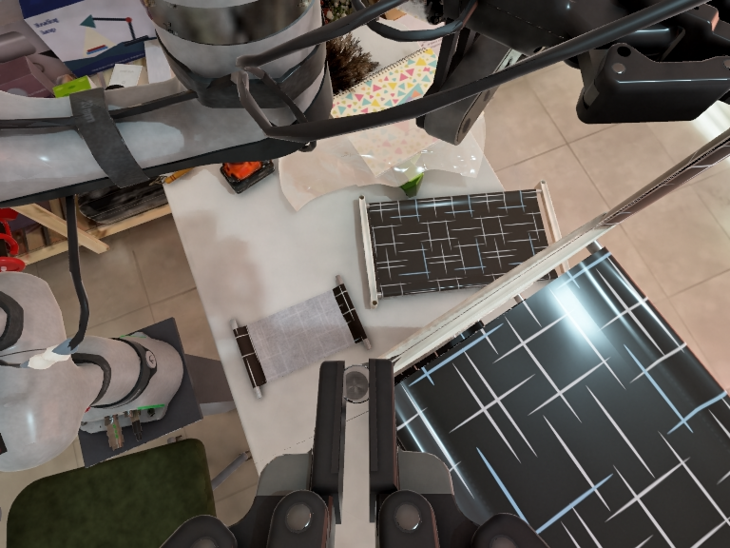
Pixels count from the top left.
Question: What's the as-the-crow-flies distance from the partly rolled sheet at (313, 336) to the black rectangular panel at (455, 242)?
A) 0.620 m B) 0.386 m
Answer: B

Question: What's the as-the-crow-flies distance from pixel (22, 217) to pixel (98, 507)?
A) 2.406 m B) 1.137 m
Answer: B

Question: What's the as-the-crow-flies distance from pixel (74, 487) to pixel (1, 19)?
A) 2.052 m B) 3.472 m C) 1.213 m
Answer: C

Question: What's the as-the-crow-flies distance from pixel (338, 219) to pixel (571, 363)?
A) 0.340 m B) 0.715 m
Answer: B

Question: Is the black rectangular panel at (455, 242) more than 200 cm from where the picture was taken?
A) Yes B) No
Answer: B

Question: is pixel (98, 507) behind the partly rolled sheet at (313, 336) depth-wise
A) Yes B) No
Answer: A

